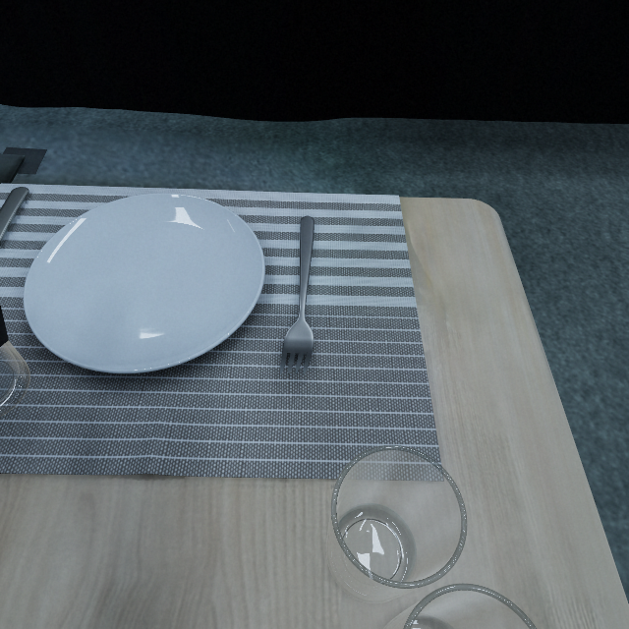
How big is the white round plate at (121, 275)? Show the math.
Physical size ≈ 20.2 cm
Edge pixels: (25, 317), (262, 249)
Apparent size = √((262 − 25)² + (317 − 249)²) = 247 px
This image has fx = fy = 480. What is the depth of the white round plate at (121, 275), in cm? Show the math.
Distance from the camera = focal length × physical size / apparent size = 480 × 20.2 / 247 = 39.3 cm
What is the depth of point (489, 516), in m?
0.329
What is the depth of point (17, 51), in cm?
122.4
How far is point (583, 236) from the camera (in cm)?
135.5
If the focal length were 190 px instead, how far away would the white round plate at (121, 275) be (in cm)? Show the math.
Distance from the camera = focal length × physical size / apparent size = 190 × 20.2 / 247 = 15.5 cm
